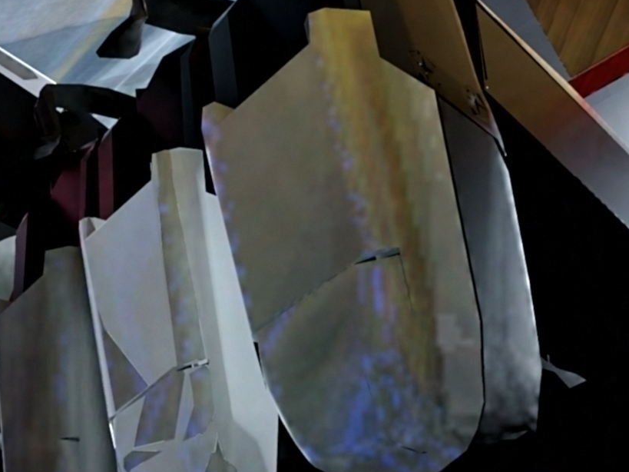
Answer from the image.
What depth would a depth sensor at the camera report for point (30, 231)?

10.4 cm, roughly.

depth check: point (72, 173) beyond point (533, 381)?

yes

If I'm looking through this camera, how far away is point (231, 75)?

7.6 cm.

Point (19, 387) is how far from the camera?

The depth is 8.7 cm.

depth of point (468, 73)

7.3 cm or so.

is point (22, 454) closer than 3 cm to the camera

no

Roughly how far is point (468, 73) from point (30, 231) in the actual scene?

~5.6 cm

